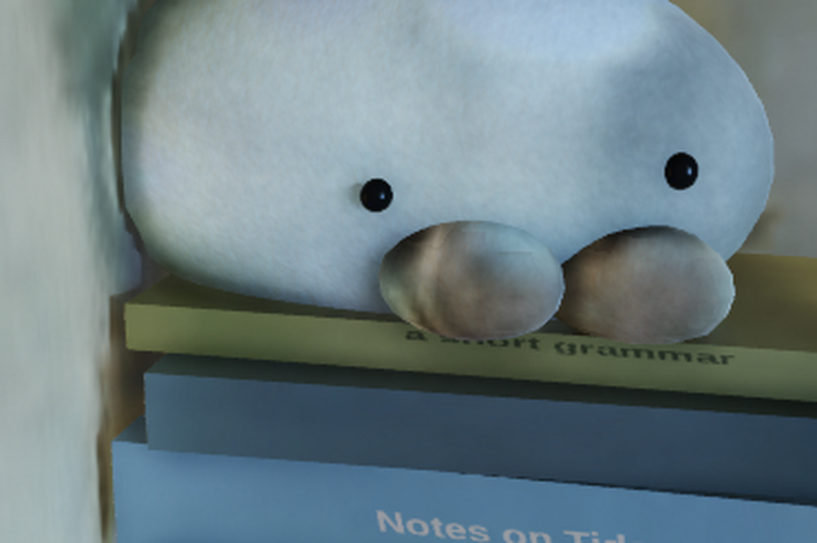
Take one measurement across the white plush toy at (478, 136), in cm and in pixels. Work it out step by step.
Physical size ≈ 17.1 cm
Edge pixels: (129, 64), (768, 197)
Apparent size = √((768 - 129)² + (197 - 64)²) = 653 px
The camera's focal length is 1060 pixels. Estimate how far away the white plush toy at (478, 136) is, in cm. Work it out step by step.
Depth = focal length × physical size / apparent size = 1060 × 17.1 / 653 = 27.8 cm
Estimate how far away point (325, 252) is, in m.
0.28
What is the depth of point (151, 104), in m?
0.28
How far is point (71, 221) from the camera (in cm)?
27.3
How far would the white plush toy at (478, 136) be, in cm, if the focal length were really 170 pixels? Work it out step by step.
Depth = focal length × physical size / apparent size = 170 × 17.1 / 653 = 4.5 cm
